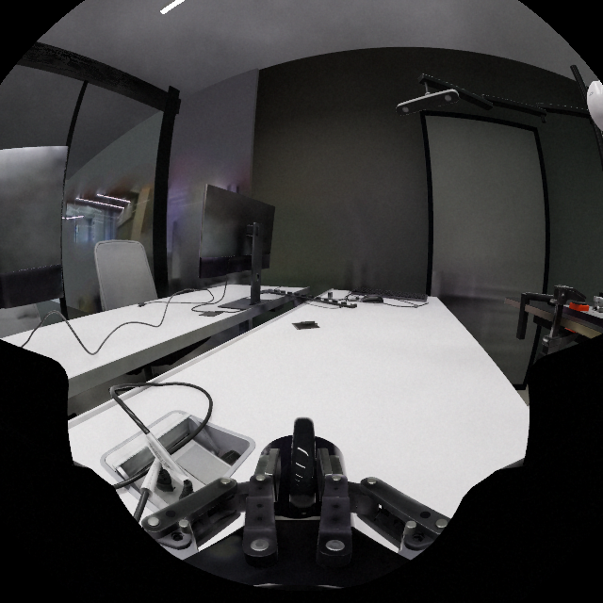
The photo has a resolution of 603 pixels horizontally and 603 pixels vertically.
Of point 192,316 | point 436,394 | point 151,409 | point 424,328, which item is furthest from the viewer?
point 192,316

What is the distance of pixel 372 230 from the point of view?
1.916 metres

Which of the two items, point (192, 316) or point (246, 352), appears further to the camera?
point (192, 316)

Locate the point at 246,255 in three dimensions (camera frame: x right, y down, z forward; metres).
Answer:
(-0.243, -0.202, 1.100)

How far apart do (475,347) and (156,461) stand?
2.484ft

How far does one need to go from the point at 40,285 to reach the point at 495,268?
7.396ft

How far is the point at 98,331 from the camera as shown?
689 millimetres

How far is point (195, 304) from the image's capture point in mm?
1160

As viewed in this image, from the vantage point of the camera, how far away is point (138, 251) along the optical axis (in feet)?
4.965

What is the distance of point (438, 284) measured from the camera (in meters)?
1.629

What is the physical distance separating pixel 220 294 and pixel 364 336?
1.001 meters

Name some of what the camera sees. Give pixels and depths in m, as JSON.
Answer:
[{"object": "screen", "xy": [228, 240], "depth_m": 0.958}]

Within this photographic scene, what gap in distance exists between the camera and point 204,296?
4.595 ft

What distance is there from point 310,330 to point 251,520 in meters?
0.721

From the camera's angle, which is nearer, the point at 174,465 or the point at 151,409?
the point at 174,465

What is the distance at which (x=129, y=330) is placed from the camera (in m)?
0.725

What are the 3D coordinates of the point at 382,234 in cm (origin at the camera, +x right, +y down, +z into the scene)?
(63.2, -52.9, 189.5)

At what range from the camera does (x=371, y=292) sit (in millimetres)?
1464
